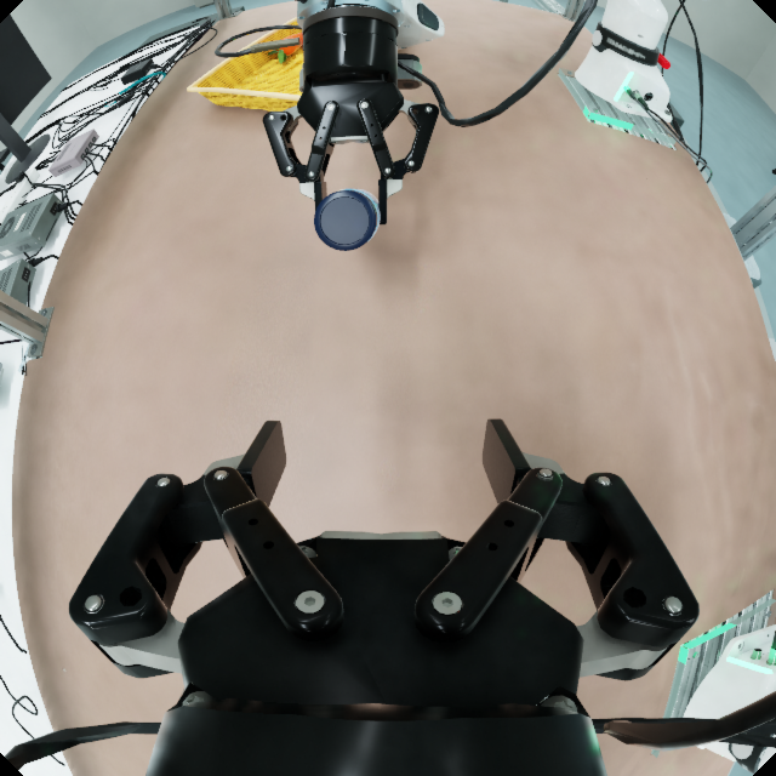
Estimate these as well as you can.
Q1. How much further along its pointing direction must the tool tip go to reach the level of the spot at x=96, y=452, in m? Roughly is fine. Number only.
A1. 0.15

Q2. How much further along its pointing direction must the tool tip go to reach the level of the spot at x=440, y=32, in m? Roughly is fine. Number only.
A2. 0.18

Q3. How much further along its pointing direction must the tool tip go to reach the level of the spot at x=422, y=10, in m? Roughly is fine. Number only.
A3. 0.16

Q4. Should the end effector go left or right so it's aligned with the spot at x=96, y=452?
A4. left

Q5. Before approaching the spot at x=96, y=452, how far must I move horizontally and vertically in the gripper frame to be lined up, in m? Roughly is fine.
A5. 0.35 to the left; 0.13 down

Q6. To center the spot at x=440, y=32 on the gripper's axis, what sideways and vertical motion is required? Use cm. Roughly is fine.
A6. 5 to the right; 29 up

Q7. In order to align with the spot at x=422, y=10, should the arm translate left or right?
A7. right

